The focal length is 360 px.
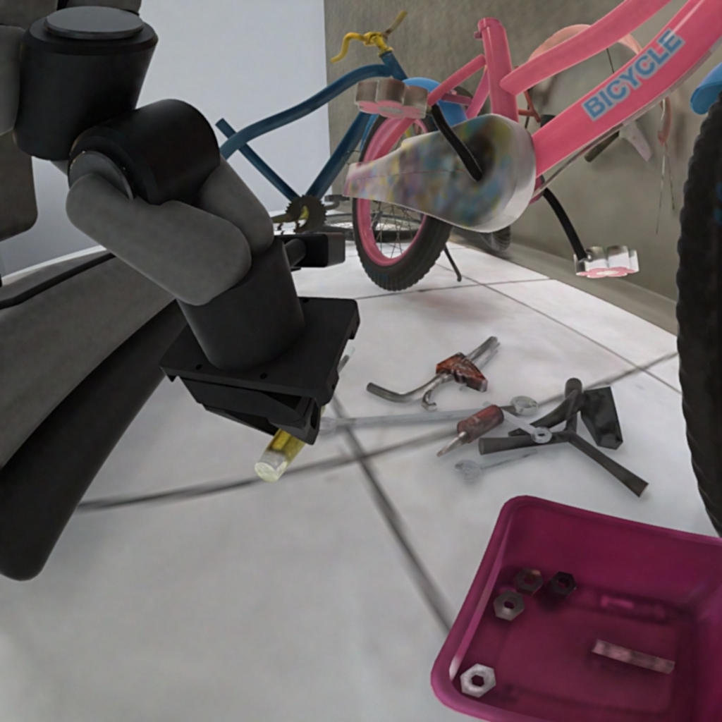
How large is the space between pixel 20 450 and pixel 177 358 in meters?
0.152

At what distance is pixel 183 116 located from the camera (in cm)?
11.6

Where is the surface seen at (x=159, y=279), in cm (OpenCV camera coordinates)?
(-7.9, -3.2, 12.6)

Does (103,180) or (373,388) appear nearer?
(103,180)

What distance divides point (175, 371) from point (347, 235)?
122.8 centimetres

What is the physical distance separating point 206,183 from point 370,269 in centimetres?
68.4

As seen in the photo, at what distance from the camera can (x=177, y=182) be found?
11.9 centimetres

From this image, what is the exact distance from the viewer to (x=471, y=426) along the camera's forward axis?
1.057 ft

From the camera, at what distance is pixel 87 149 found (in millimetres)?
96

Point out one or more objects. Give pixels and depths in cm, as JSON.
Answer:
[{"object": "long silver combination wrench", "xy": [347, 420], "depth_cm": 36.6}, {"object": "small silver wrench", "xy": [474, 464], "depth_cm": 29.6}, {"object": "yellow screwdriver", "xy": [284, 446], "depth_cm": 22.8}]

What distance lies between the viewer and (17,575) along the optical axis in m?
0.129

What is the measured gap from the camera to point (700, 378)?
14.6cm

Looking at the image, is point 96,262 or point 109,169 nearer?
point 109,169

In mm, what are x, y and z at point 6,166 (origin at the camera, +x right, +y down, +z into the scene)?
(-404, -221, 230)

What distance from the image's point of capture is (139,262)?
119 mm

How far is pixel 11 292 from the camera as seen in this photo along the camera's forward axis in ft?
0.694

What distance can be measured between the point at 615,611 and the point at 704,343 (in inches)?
6.96

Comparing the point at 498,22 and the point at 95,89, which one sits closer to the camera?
the point at 95,89
